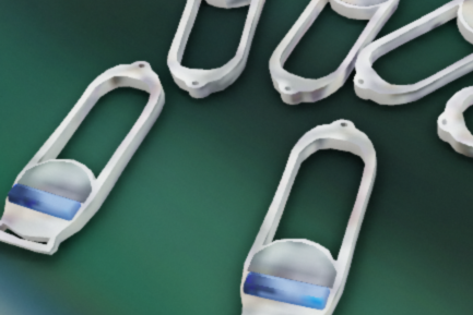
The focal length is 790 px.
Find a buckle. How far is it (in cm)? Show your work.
Pixel: (66, 185)
Edges: (16, 245), (153, 72)
Size in pixels = √((153 − 16)² + (245 − 72)²) = 221 px
True size ≈ 14.6 cm
Depth = focal length × true size / size in pixels = 790 × 14.6 / 221 = 52.2 cm
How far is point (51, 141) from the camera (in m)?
0.518
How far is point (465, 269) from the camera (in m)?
0.448
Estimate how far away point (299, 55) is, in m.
0.564
